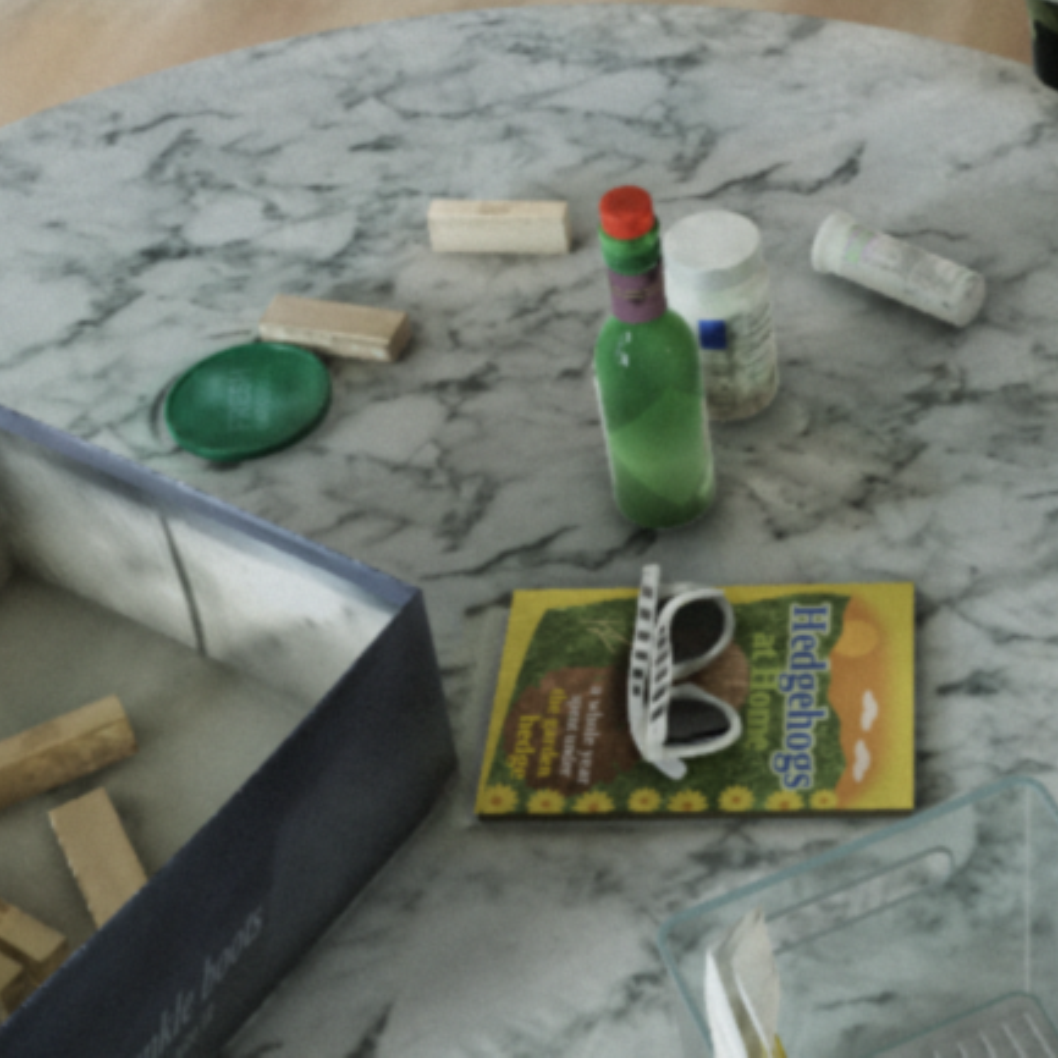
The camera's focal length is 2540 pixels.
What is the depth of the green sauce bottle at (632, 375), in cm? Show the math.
True size ~ 4.9 cm
Edges: (594, 381), (700, 367)
Apparent size = sqrt((700 - 594)**2 + (381 - 367)**2) = 107 px
Depth = focal length * true size / apparent size = 2540 * 4.9 / 107 = 116.3 cm
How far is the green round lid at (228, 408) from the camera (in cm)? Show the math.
True size ~ 8.4 cm
Edges: (168, 428), (329, 375)
Apparent size = sqrt((329 - 168)**2 + (428 - 375)**2) = 169 px
Depth = focal length * true size / apparent size = 2540 * 8.4 / 169 = 126.2 cm
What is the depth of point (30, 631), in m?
1.179
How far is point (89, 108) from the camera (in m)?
1.510
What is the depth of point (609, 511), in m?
1.215
